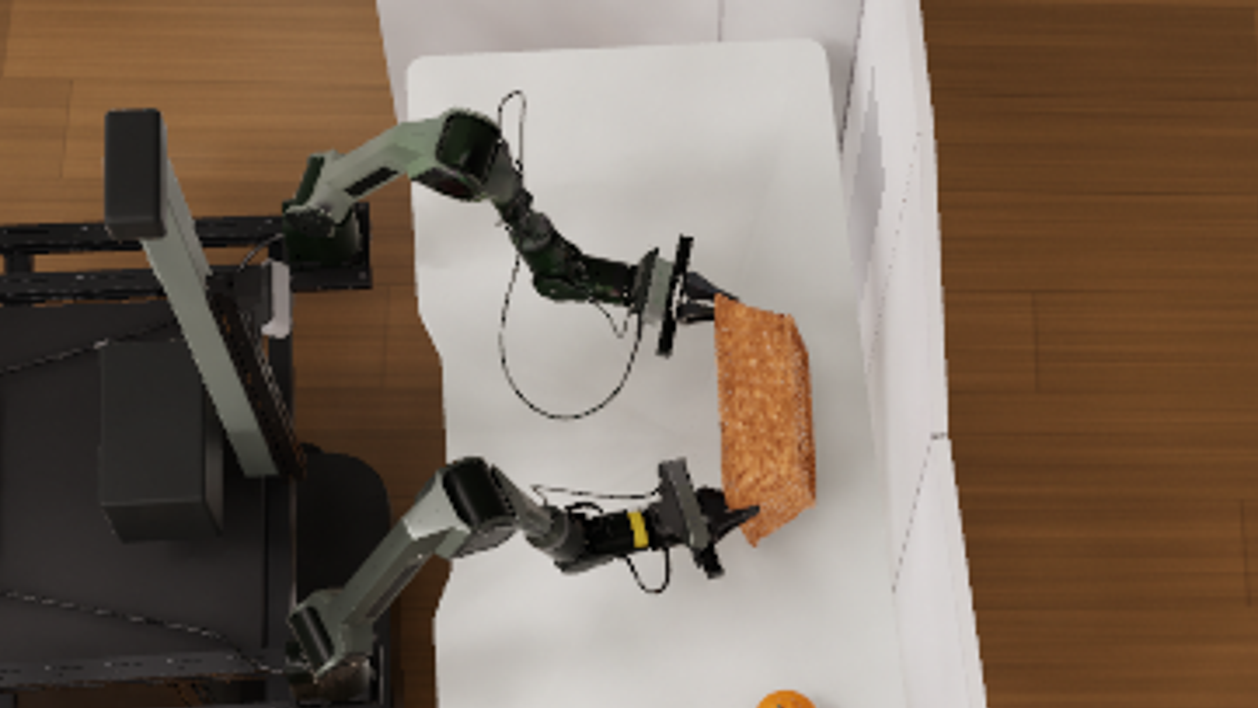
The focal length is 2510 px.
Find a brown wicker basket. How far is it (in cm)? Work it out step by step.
Pixel: (757, 385)
Endpoints: (760, 310), (772, 532)
Size in pixels = sqrt((772 - 760)^2 + (532 - 310)^2) = 222 px
Real size ≈ 28.5 cm
Distance from the camera = focal length * real size / size in pixels = 2510 * 28.5 / 222 = 322.2 cm
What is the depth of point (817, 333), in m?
3.414
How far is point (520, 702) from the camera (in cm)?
319.2
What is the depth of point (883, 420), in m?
3.441
